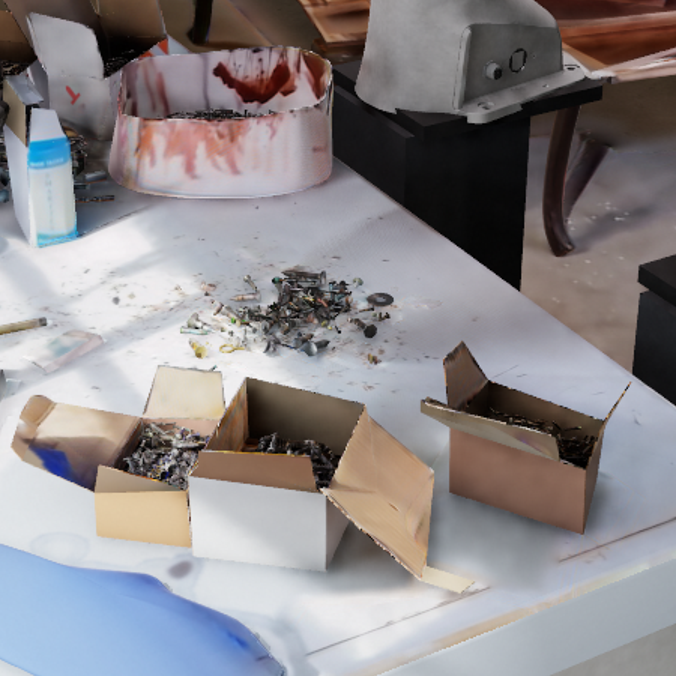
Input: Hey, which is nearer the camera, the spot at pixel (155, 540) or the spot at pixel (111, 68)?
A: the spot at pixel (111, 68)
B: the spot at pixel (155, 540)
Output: B
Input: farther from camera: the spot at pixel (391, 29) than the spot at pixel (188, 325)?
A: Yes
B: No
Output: A
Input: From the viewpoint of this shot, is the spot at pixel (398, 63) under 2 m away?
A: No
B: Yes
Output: B
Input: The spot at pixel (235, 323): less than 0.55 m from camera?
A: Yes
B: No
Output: B
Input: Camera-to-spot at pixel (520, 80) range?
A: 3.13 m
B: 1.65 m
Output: B
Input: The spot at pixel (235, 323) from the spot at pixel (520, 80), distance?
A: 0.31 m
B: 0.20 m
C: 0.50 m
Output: C
